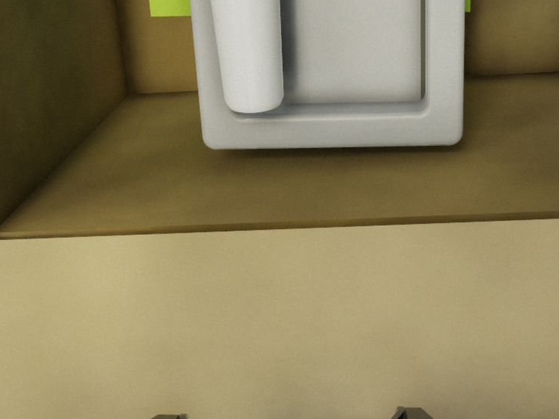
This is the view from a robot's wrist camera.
<question>Guess how far the surface at (x=389, y=196) is from the lens. I need it in millimetres.</question>
<answer>199</answer>
<question>How much farther from the viewer is the surface at (x=184, y=55) than the surface at (x=535, y=274), in millimetres?</question>
<answer>107</answer>
<question>Estimate how far the surface at (x=535, y=274) lies from the surface at (x=389, y=196) in the physical scene. I need it in millimetres.</question>
<answer>35</answer>
